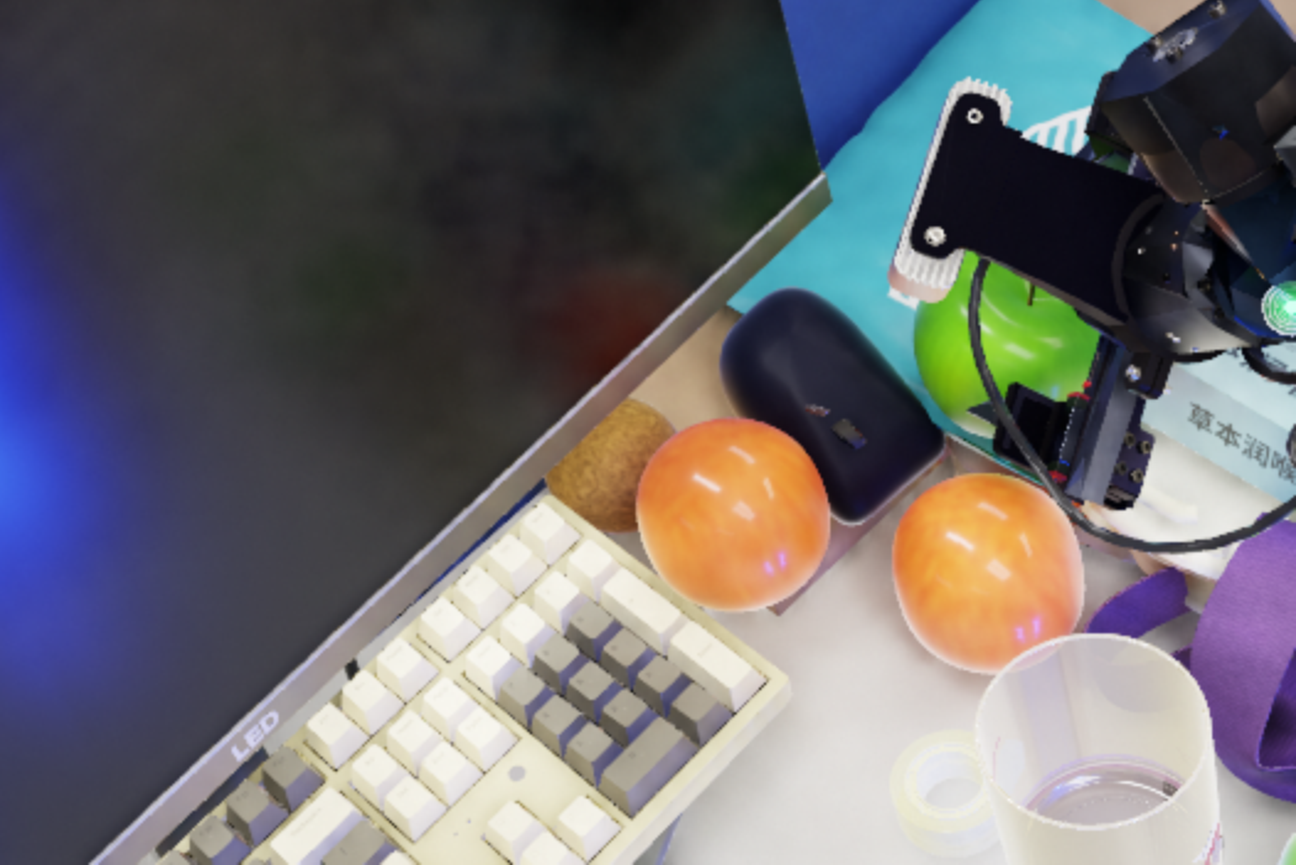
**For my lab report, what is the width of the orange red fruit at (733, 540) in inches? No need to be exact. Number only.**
3

